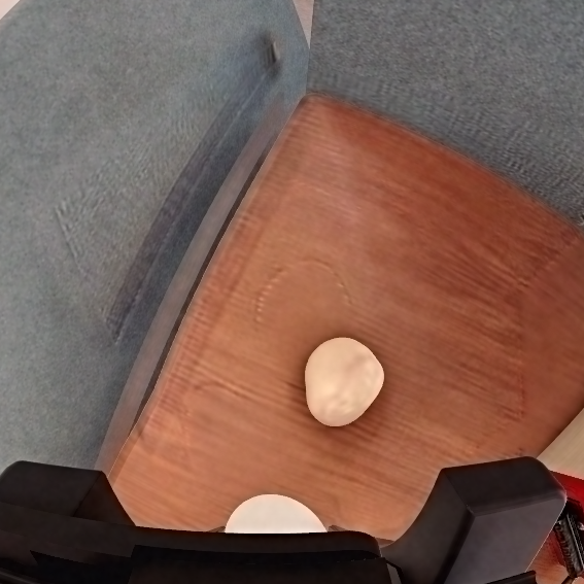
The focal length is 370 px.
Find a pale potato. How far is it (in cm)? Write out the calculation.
Position in the image: (352, 377)
Opposite edges: (310, 410), (370, 350)
Size in pixels = √((370 − 310)² + (410 − 350)²) = 85 px
Physical size ≈ 4.7 cm
Depth = focal length × physical size ÷ size in pixels = 370 × 4.7 ÷ 85 = 20.5 cm
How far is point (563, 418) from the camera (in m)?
0.229
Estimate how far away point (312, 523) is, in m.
0.132
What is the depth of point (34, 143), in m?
0.163
